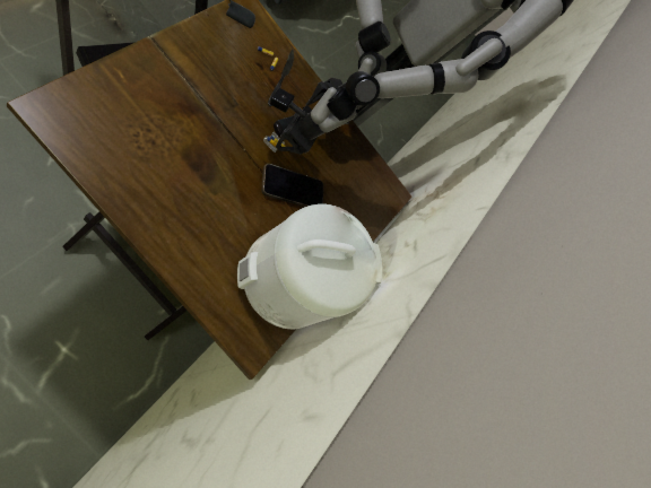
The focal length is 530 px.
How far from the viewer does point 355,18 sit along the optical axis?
112.13 inches

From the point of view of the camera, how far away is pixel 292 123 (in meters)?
1.223

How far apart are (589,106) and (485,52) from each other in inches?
9.85

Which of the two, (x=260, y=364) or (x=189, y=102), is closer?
(x=260, y=364)

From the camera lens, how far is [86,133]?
1.063 meters

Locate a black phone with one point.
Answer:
(278, 183)

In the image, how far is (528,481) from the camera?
42.9 centimetres

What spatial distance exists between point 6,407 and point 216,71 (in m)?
1.114

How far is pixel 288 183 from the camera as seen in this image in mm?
1294

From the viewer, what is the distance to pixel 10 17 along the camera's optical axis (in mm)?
1817

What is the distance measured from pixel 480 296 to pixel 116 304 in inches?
52.83

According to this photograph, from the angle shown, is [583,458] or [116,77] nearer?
[583,458]

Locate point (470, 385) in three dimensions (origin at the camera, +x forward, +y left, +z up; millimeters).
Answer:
(592, -160, -157)

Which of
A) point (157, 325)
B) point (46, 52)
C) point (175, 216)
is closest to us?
point (175, 216)

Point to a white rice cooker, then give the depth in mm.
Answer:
(321, 242), 965 mm

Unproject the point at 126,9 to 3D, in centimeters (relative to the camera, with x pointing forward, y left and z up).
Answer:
(208.3, 79.5, 93.4)

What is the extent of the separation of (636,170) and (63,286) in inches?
62.00

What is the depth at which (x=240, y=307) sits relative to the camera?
1.138 m

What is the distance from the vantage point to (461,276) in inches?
33.88
